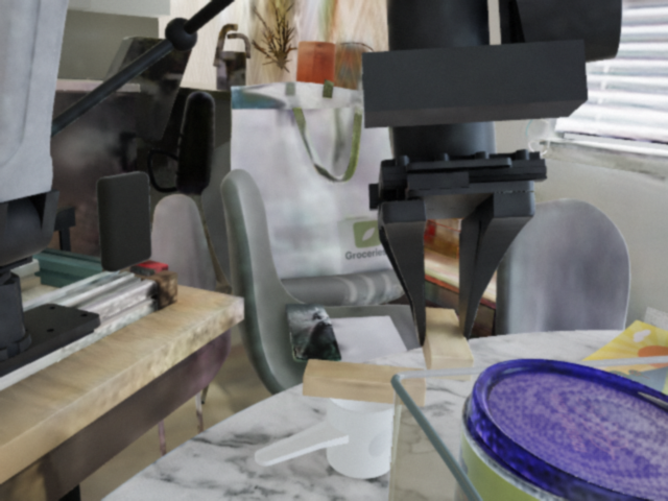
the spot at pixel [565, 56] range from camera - 0.248m
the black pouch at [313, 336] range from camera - 1.219m
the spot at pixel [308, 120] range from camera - 1.501m
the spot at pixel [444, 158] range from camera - 0.303m
